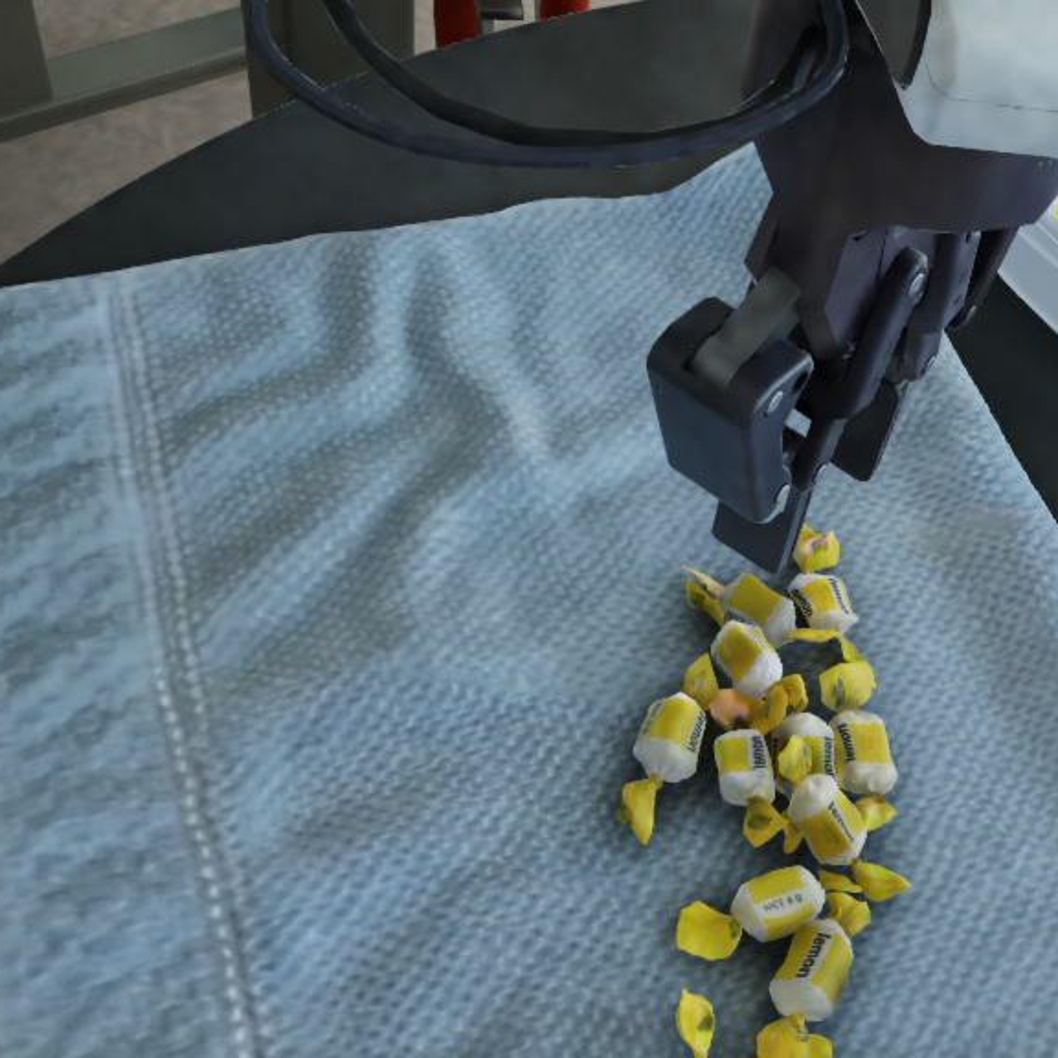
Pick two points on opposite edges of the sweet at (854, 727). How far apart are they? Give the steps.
Real size ≈ 4.9 cm
Edge pixels: (839, 665), (879, 826)
Size in pixels = √((879 - 839)² + (826 - 665)²) = 166 px
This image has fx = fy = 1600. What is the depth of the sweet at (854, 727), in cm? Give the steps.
Depth = focal length · real size / size in pixels = 1600 · 4.9 / 166 = 47.2 cm
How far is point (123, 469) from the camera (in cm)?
48.8
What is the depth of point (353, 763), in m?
0.440
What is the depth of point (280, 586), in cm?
46.7
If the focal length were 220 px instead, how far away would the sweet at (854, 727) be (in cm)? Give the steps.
Depth = focal length · real size / size in pixels = 220 · 4.9 / 166 = 6.5 cm
